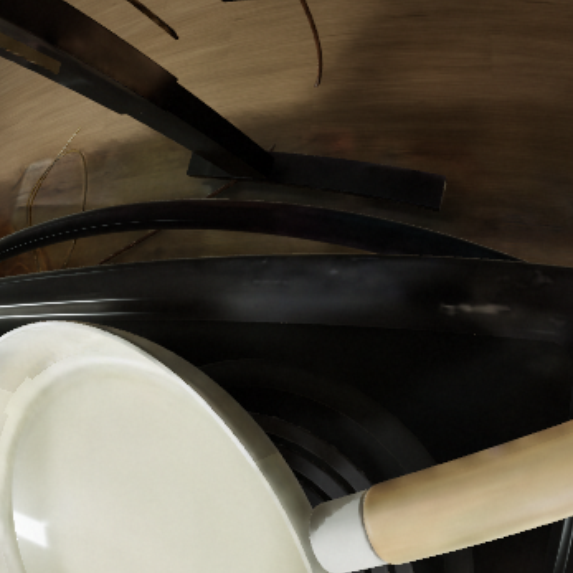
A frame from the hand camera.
Prompt: From where the camera sits, does the black curved bar at column 66, row 228 lie nearer than the pan at column 104, row 520? Reply YES or NO.
Response: NO

Prompt: From where the camera sits, does pixel column 88, row 58 lie nearer than pixel column 446, row 170? Reply YES or NO.
Response: YES

Prompt: From where the camera sits, does pixel column 266, row 537 lie nearer than pixel column 27, row 359? Reply YES or NO.
Response: YES

Prompt: From where the camera sits, does pixel column 311, row 136 lie nearer than pixel column 489, row 425? Reply YES or NO.
Response: NO

Prompt: Give me the depth of pixel column 474, row 142. Measure in centimeters.
Response: 108.7 cm

